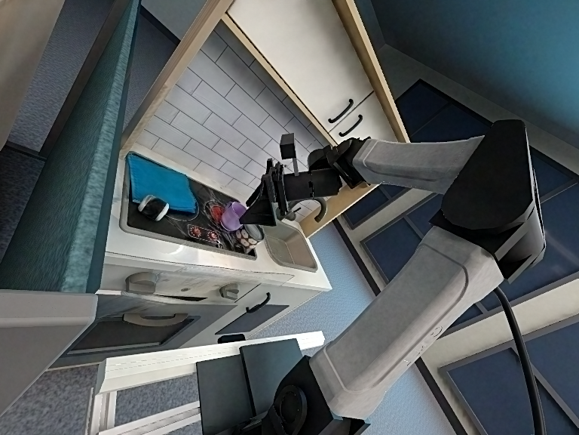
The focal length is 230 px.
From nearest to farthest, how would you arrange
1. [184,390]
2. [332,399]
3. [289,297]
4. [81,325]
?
1. [81,325]
2. [332,399]
3. [289,297]
4. [184,390]

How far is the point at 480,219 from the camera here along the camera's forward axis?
0.195m

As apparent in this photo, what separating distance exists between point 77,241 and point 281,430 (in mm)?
233

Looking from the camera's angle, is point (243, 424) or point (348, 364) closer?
point (348, 364)

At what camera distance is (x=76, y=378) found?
0.656 m

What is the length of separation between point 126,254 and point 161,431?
20.7 centimetres

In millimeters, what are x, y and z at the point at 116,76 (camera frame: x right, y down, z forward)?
(-234, -190, 313)

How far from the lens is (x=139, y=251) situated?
0.328 m

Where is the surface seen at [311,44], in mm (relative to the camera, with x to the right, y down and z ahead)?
(37, -287, 384)

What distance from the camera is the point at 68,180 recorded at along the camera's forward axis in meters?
0.268

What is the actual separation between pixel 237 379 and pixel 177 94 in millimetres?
491

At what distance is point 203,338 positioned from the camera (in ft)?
2.304

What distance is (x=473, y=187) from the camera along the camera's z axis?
0.212m

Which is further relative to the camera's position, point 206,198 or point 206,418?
point 206,198

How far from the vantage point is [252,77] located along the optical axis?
1.475 ft

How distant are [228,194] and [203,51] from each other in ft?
1.037

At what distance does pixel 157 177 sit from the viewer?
43.1cm
